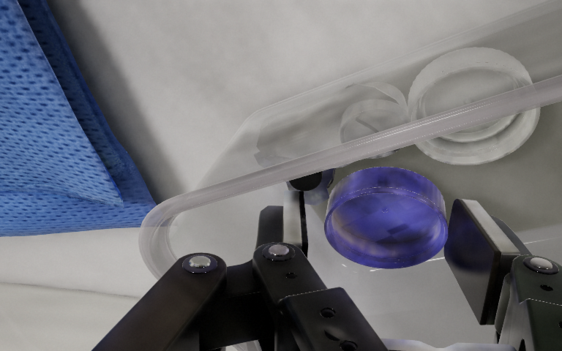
**Out of point [100, 207] and point [34, 212], which is closer to the end effector?
Options: point [100, 207] | point [34, 212]**
point [100, 207]

**how much further forward from fingertips to point [370, 218]
Answer in millimetres.**
8 mm

